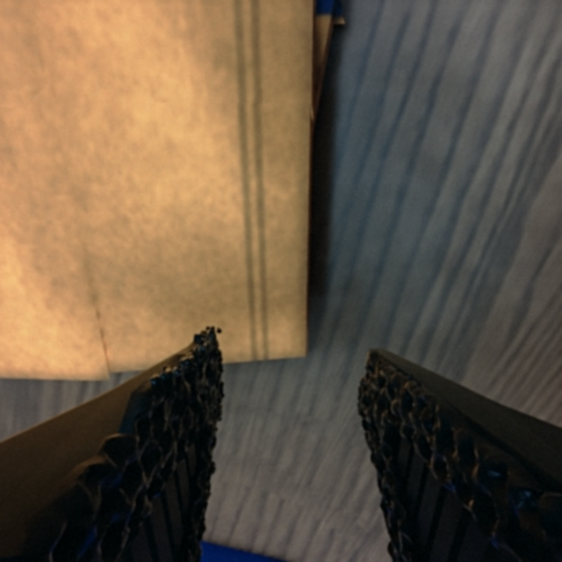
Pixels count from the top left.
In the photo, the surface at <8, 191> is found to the left of the gripper.
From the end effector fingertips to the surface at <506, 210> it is 8.8 cm.
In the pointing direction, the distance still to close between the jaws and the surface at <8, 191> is 2.6 cm.
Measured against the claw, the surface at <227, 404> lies left.
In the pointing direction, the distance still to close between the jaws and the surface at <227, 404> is 4.8 cm.
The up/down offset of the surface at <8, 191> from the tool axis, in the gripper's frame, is 3.6 cm up.
